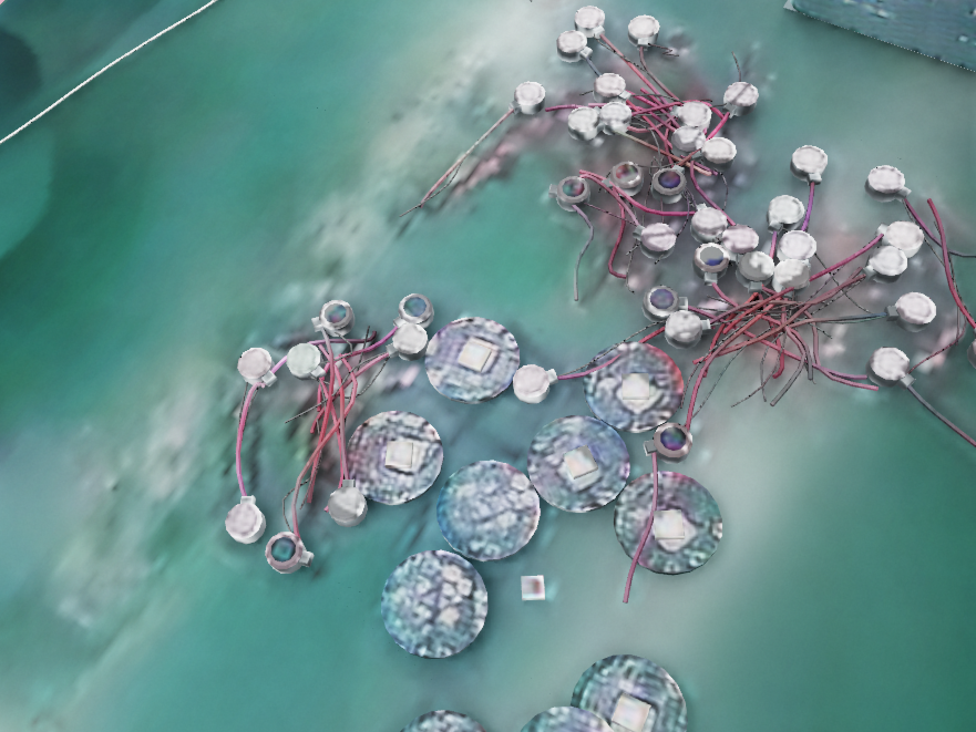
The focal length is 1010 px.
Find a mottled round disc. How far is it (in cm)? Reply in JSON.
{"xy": [403, 466], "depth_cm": 21.3}
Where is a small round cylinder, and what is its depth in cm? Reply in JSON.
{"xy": [302, 353], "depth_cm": 22.7}
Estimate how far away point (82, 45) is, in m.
0.291
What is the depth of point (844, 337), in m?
0.218
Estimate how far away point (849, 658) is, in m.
0.188
